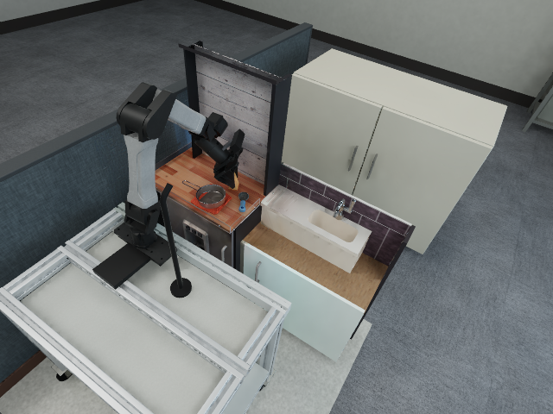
The distance from the camera to the silver metal container at pixel <212, 198> is 1.18 m.
From the look of it, the spot at <344, 294> is 1.11 m from the camera.
The spot at <314, 204> sits 1.22 m from the camera.
Comparing the spot at <32, 309> with the spot at <530, 338>, the nearer to the camera is the spot at <32, 309>.
The depth of the spot at <384, 355> is 1.43 m.
Relative to the camera, the spot at <397, 279> sits at a depth of 1.71 m.
distance from the spot at <397, 279> to the silver metal container at pixel <212, 198> is roughly 1.05 m
The estimated depth of the spot at <65, 110> from the camera is 2.48 m.
